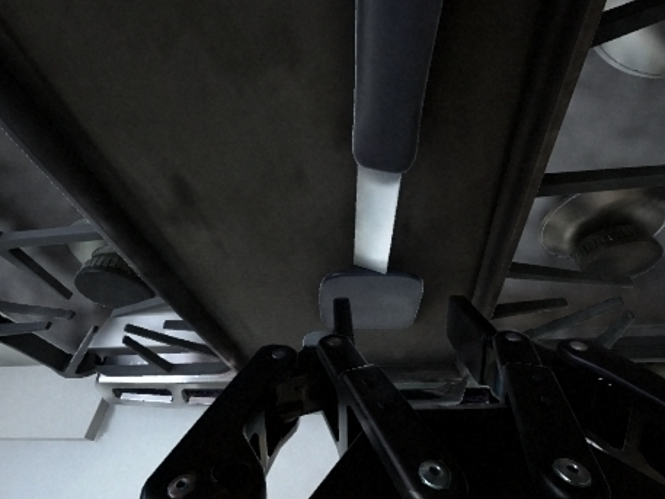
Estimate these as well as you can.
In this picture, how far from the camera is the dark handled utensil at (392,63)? 11.3cm
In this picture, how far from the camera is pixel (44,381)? 54.7cm
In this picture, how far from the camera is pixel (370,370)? 9.8cm
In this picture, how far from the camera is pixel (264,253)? 22.2cm
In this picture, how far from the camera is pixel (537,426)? 7.8cm
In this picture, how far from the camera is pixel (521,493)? 7.0cm
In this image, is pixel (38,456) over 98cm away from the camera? no
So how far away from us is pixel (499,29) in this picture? 12.1cm
